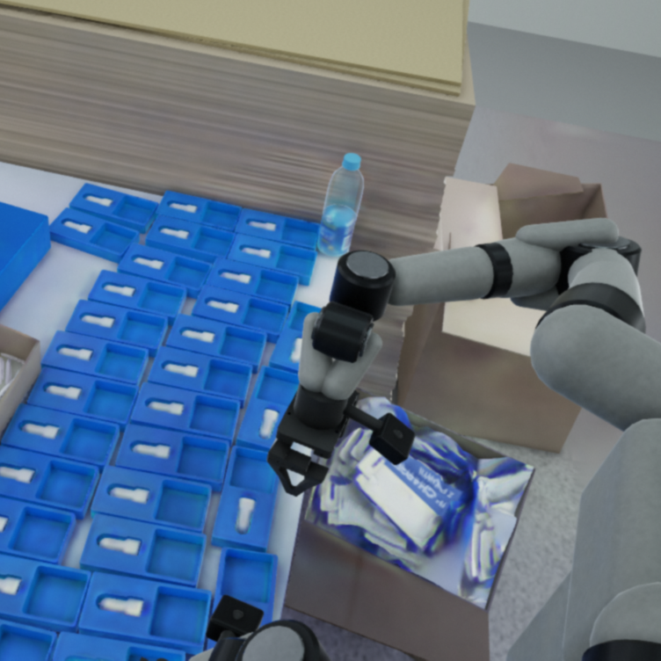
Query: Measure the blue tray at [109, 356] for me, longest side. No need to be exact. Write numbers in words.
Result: seventeen centimetres
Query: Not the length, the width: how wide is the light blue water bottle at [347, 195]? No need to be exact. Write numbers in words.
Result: seven centimetres
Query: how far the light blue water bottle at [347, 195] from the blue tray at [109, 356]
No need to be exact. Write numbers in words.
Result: fifty-two centimetres
